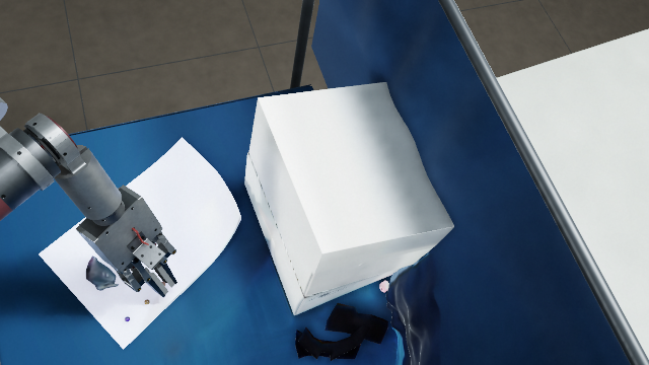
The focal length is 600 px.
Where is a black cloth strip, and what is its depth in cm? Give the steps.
Position in the image: (338, 321)
Edge pixels: (340, 358), (343, 304)
Span in the image = √((343 - 340)² + (358 - 304)²) = 54 px
True span ≈ 8.5 cm
Depth = focal length × true span / span in the image = 600 × 8.5 / 54 = 94.4 cm
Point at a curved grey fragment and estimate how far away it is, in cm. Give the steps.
Position in the image: (100, 275)
Edge pixels: (87, 264), (112, 286)
Span in the image = √((112 - 87)² + (286 - 264)²) = 33 px
True span ≈ 5.3 cm
Depth = focal length × true span / span in the image = 600 × 5.3 / 33 = 96.4 cm
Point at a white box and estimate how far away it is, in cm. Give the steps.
Position in the image: (358, 172)
Edge pixels: (313, 91), (383, 272)
Span in the image = √((383 - 313)² + (272 - 91)²) = 194 px
True span ≈ 28.4 cm
Depth = focal length × true span / span in the image = 600 × 28.4 / 194 = 87.8 cm
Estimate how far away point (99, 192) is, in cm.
72.2
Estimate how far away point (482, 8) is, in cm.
242.6
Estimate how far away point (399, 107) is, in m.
0.886
